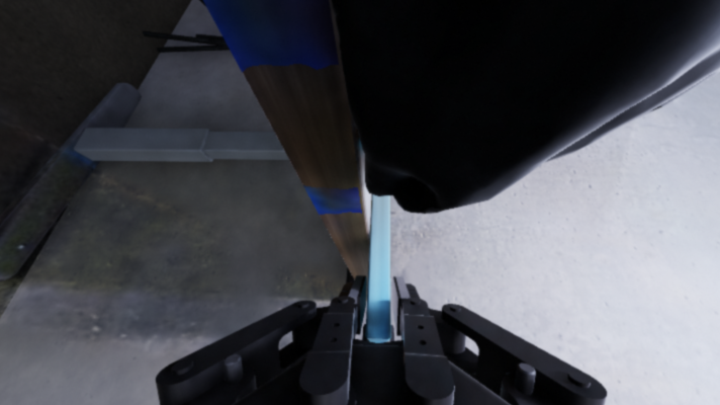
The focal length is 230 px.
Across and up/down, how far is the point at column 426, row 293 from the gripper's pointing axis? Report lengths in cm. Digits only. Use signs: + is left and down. (-10.7, 16.1)
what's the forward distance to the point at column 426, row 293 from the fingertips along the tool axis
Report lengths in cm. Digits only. 36.9
